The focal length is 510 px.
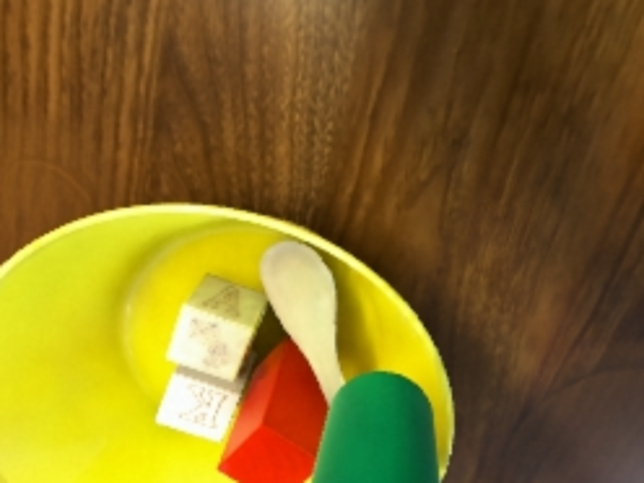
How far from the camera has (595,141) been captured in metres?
0.193

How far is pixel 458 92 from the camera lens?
0.193 m

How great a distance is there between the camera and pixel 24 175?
0.235m

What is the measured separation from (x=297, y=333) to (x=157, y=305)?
0.070 m

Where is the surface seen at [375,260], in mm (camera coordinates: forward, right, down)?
(231, 28, 7)

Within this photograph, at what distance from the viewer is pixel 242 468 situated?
20.5 centimetres

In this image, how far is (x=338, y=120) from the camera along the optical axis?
205 mm

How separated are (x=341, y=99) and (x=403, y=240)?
0.222 ft

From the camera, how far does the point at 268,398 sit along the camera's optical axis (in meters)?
0.208

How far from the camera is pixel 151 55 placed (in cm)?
20.5

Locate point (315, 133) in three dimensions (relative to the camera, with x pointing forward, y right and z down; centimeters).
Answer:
(20.9, 0.1, -4.6)

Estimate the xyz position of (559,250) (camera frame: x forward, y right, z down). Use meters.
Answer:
(0.216, 0.111, 0.003)

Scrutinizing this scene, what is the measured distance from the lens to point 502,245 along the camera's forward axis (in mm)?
219

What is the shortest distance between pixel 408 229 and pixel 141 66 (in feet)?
0.418

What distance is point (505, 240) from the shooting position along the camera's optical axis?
21.8cm
